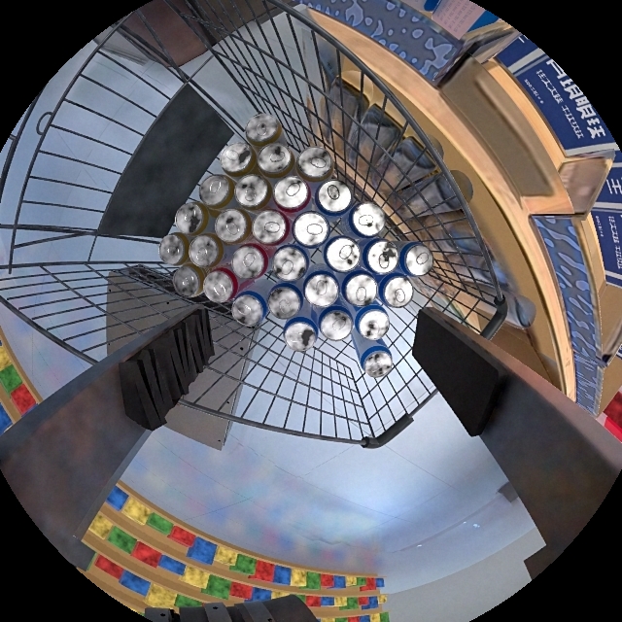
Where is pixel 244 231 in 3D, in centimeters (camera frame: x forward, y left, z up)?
(36.6, 10.8, 12.9)

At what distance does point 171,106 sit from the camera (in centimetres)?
20.7

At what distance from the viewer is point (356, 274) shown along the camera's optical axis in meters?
0.388

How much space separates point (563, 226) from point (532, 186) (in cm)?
4.8

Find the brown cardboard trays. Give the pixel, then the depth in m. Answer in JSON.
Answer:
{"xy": [520, 138], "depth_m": 0.102}

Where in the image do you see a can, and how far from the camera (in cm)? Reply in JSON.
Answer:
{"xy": [245, 308], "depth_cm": 40.2}

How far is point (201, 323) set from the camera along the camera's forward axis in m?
0.078

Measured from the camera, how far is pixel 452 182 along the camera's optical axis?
19.1cm

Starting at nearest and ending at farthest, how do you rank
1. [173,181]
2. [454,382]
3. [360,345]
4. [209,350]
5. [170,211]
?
1. [454,382]
2. [209,350]
3. [173,181]
4. [170,211]
5. [360,345]

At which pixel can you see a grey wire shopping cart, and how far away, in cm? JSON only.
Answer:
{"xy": [172, 165], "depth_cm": 29.5}

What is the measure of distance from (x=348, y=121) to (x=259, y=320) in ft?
1.217

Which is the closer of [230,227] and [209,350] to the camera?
[209,350]

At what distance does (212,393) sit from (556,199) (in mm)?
825

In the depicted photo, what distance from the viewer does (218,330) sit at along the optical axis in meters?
0.600

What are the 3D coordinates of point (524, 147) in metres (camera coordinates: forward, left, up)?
(0.106, -0.173, 0.133)

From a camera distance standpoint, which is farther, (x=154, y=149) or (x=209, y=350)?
(x=154, y=149)

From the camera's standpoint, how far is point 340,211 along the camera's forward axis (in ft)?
1.154

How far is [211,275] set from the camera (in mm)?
388

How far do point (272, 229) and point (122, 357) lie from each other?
0.353 m

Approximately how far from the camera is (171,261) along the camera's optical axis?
1.248ft
